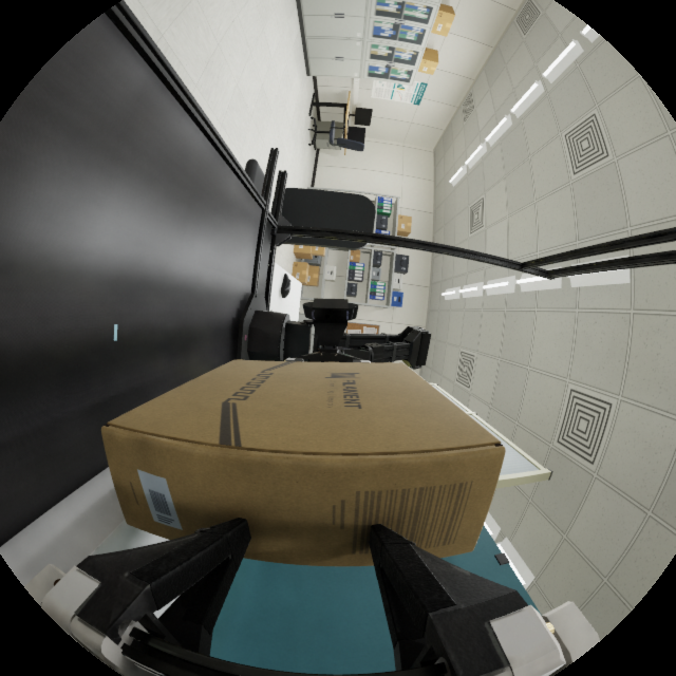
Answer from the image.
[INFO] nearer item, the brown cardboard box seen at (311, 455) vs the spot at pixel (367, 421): The brown cardboard box seen at (311, 455).
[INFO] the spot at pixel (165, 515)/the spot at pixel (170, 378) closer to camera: The spot at pixel (165, 515).
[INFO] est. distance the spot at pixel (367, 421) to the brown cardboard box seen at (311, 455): 4.3 centimetres.
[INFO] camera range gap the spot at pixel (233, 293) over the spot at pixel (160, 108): 34.2 centimetres.
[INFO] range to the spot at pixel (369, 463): 9.9 centimetres.
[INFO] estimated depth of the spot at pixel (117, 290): 20.3 centimetres.
